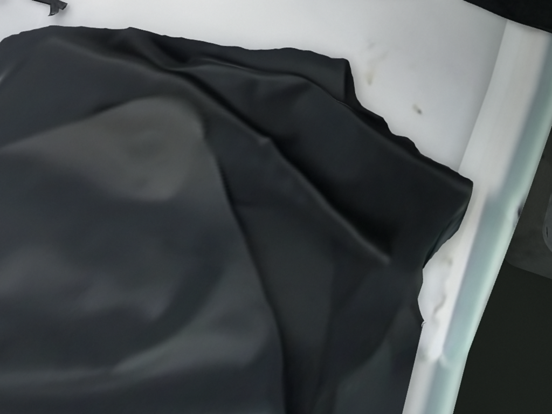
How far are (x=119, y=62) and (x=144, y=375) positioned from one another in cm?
24.6

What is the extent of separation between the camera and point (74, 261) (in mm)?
398

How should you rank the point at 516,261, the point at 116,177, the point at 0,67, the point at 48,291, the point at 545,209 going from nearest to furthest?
the point at 48,291 → the point at 116,177 → the point at 0,67 → the point at 545,209 → the point at 516,261

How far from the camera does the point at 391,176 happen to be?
1.388 feet

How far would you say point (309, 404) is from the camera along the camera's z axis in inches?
15.02

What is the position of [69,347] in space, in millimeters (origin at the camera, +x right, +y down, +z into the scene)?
(-153, 104, 380)

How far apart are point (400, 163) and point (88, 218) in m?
0.256

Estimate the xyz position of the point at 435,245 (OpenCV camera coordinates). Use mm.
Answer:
(130, 32, 421)

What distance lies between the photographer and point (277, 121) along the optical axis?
1.403ft

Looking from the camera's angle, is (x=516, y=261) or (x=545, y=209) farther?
(x=516, y=261)

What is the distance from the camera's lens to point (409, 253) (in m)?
0.414

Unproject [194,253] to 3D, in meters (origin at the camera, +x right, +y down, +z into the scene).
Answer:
(-0.064, 0.036, 0.405)

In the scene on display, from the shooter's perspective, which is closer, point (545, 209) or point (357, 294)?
point (357, 294)

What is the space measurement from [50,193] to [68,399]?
157 millimetres

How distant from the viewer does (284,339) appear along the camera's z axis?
1.264ft

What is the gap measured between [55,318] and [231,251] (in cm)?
14.1

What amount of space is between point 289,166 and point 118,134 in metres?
0.141

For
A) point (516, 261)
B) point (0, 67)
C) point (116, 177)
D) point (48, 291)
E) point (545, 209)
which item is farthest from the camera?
point (516, 261)

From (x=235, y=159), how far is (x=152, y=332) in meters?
0.149

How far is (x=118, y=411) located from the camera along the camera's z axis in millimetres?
366

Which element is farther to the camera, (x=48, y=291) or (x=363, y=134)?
(x=363, y=134)

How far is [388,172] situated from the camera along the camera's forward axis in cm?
42.4

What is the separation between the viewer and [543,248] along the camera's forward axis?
95.5cm
